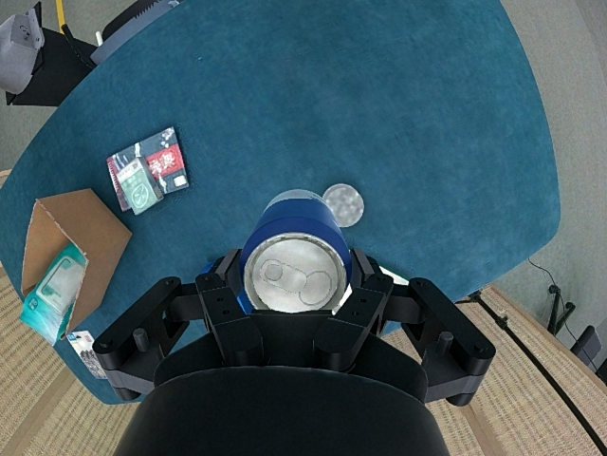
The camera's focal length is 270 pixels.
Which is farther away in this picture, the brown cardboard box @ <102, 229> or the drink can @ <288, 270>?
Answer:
The brown cardboard box
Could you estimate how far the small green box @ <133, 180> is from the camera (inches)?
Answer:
Approx. 14.4 inches
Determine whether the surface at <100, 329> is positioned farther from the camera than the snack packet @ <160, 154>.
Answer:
Yep
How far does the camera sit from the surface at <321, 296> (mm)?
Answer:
Approx. 147 millimeters
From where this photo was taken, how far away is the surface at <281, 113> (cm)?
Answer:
Approx. 37.4 centimeters
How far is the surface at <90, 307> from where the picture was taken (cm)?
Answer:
Approx. 41.7 centimeters
